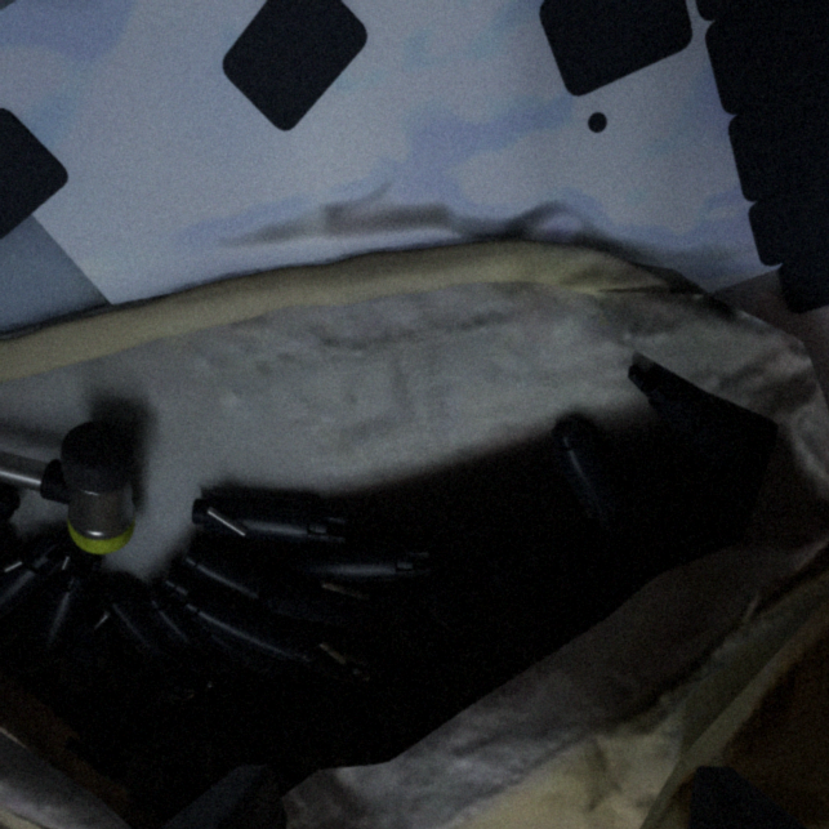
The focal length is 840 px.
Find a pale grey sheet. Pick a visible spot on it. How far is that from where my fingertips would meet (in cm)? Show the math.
Where the fingertips would meet: pixel (486, 802), depth ≈ 11.9 cm
Pale grey sheet: pixel (41, 261), depth ≈ 27.5 cm
Ahead = object depth − fingertip depth = 27.5 − 11.9 = 15.6 cm
Right of the fingertips ≈ -14.8 cm
Down from the fingertips ≈ -12.1 cm
Distance = √(ahead² + right² + down²) = √(15.6² + (-14.8)² + (-12.1)²) = 24.7 cm
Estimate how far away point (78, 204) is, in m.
0.26
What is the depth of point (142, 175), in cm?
25.5
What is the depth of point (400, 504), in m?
0.35
